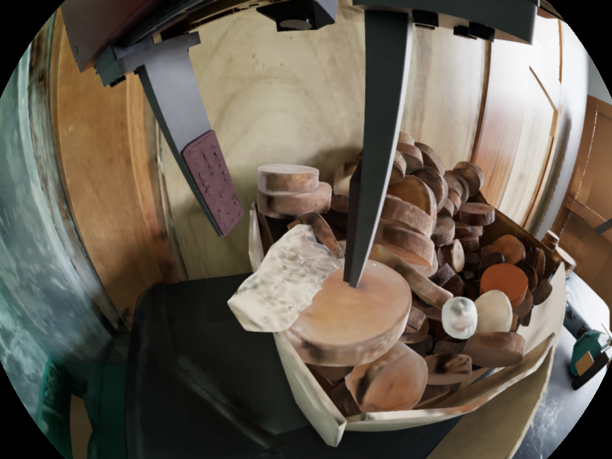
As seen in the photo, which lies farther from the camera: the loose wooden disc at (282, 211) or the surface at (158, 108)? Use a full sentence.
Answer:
Of the pair the loose wooden disc at (282, 211) and the surface at (158, 108), the one farther out is the loose wooden disc at (282, 211).
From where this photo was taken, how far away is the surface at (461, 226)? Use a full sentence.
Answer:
The surface at (461, 226) lies at roughly 0.280 meters from the camera.
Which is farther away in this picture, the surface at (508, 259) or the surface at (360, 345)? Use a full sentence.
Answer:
Of the surface at (508, 259) and the surface at (360, 345), the more remote from the camera is the surface at (508, 259).
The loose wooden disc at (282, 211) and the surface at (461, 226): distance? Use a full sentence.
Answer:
A straight line from the loose wooden disc at (282, 211) to the surface at (461, 226) would be 0.258 meters long.
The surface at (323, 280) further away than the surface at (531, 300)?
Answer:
no
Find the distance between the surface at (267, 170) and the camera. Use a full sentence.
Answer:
Relative to the camera, the surface at (267, 170) sits at a depth of 0.207 meters.
